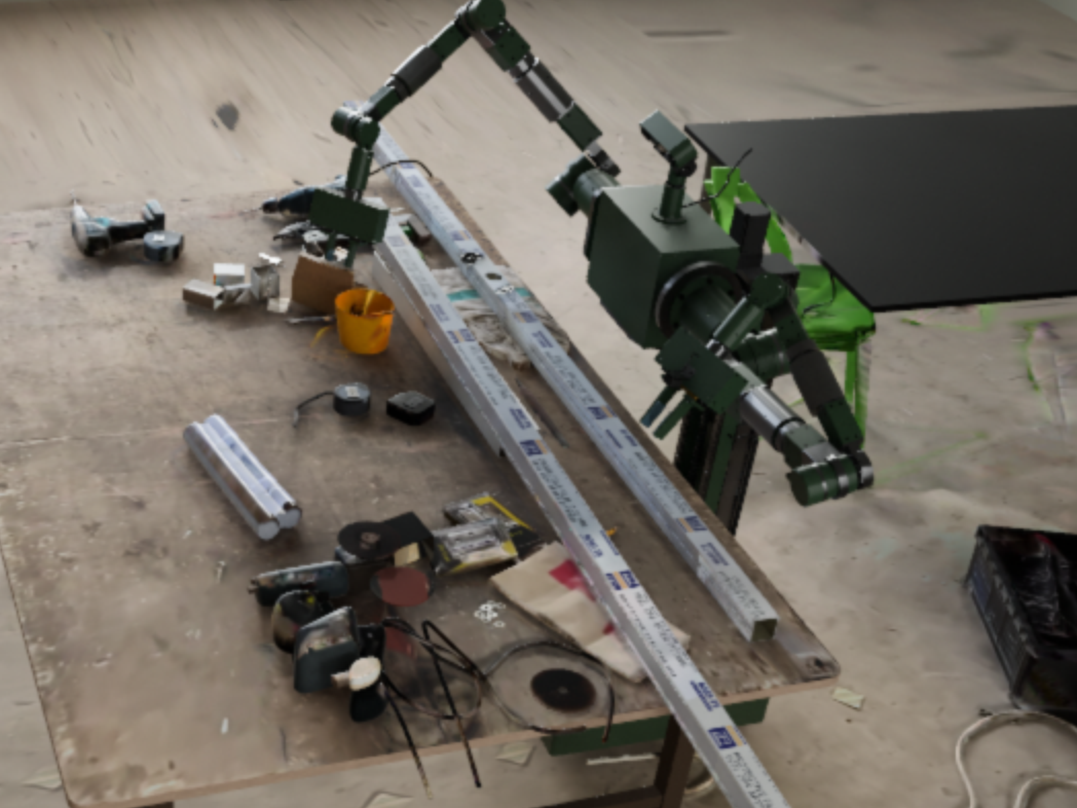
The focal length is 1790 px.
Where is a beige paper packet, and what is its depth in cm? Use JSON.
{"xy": [574, 607], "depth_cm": 288.0}
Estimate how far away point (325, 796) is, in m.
3.710
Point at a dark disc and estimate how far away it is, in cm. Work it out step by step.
Pixel: (574, 683)
Opposite edges: (530, 682), (595, 698)
Span in pixels = √((595 - 530)² + (698 - 682)²) = 67 px
True span ≈ 10.2 cm
Depth = focal length · true span / span in pixels = 1790 · 10.2 / 67 = 272.5 cm
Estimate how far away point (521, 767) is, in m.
3.823
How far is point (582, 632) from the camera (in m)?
2.835
